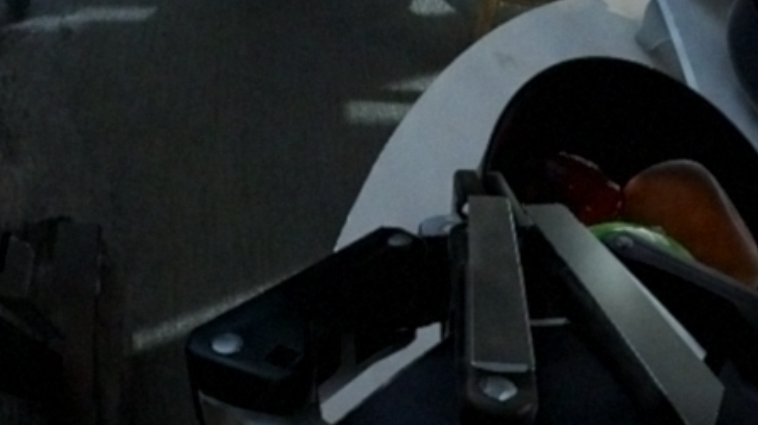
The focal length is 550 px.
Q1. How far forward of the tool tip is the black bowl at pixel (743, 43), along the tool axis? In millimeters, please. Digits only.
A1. 214

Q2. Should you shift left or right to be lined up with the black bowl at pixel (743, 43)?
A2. right

